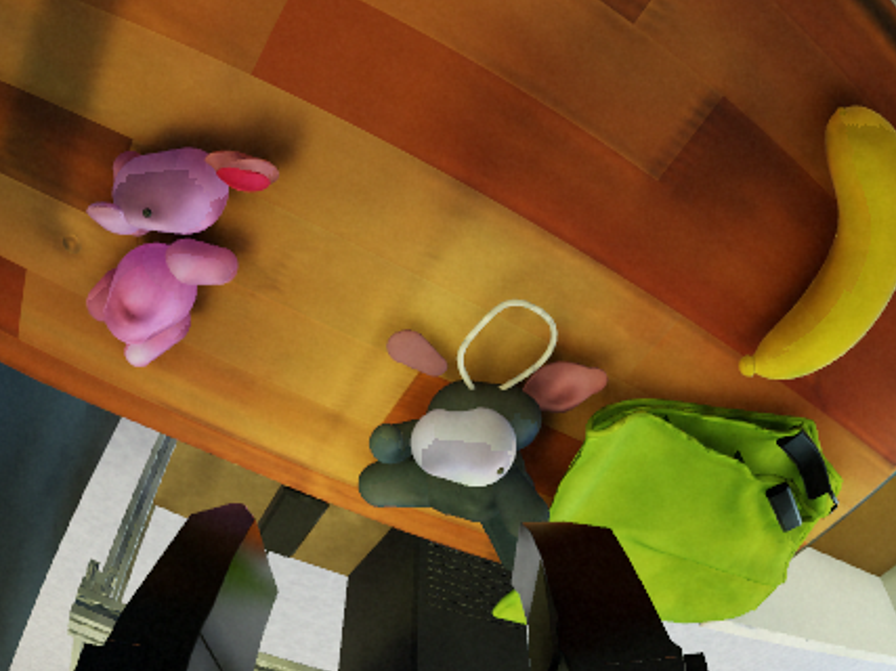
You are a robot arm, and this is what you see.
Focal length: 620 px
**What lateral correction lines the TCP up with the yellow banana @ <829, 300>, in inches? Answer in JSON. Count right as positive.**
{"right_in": 4.8}

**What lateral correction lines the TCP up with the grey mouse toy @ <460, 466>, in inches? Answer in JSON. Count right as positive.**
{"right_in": 0.6}

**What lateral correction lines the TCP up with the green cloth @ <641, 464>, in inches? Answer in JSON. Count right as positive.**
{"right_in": 3.2}

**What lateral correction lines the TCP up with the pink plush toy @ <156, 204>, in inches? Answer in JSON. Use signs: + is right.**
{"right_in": -2.4}

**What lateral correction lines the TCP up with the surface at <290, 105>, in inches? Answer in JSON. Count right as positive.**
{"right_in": -1.1}

